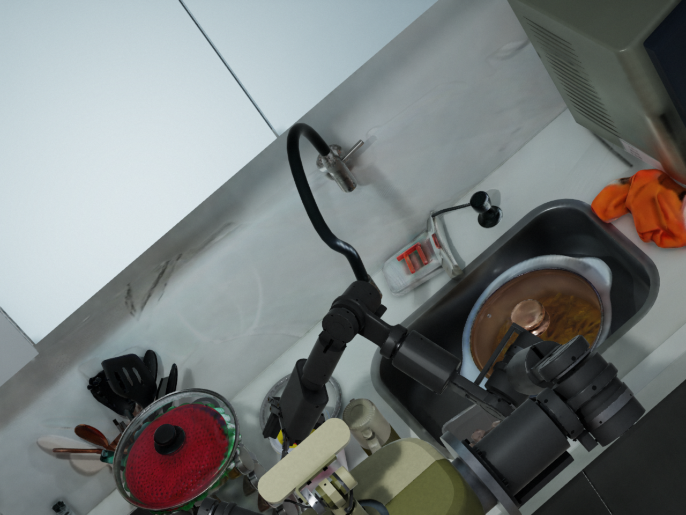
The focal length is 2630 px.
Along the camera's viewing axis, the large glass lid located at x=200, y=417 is 4.42 m out.
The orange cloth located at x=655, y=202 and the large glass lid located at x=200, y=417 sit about 0.91 m from each other.
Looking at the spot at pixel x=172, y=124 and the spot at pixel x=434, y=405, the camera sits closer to the spot at pixel x=172, y=124.
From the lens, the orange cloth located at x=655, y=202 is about 4.67 m away.
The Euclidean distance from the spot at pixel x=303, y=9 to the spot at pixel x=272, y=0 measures 0.06 m.
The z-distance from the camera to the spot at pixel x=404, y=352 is 4.16 m.
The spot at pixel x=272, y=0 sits 3.85 m from the camera.
